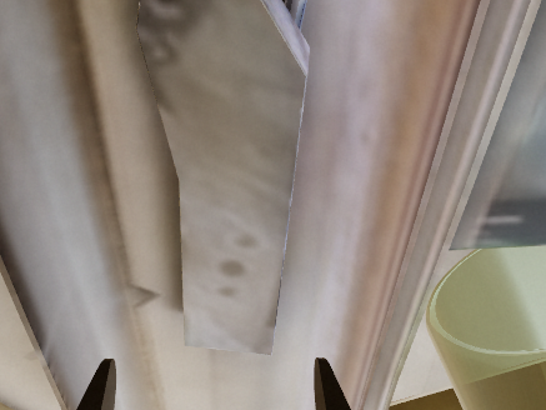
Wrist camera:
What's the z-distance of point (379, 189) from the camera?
roughly 138 mm
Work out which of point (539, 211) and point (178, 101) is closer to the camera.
point (178, 101)
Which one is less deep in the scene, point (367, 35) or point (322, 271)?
point (367, 35)
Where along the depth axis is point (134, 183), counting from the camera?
roughly 136 mm
